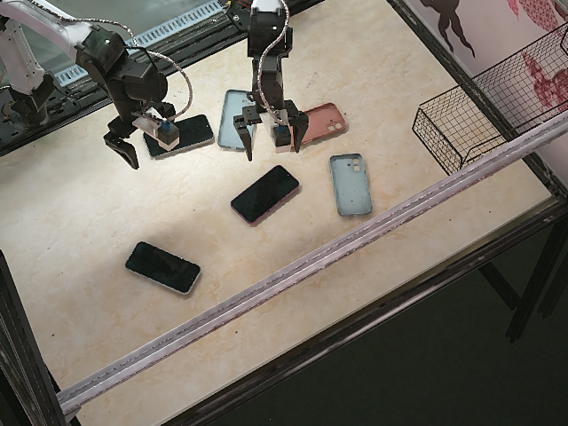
What's the distance to the black phone @ (275, 180) from the camera position, in meters? Number only. -> 2.6
What's the distance to the pink phone case @ (319, 115) from the camera position, in meters? Number only. -> 2.7
What's the distance to the grey-blue phone case @ (349, 193) from the camera position, in meters? Number only. -> 2.6
What's the distance to the point at (518, 331) from the camera position, in meters? Number only. -> 3.2
What's the distance to the point at (259, 105) from the camera position, in meters? Number only. -> 2.4
What's the distance to the point at (312, 199) from the camera position, in meters? Number only. -> 2.6
Is the point at (115, 139) set back farther from the camera than the point at (371, 57)? -> No.
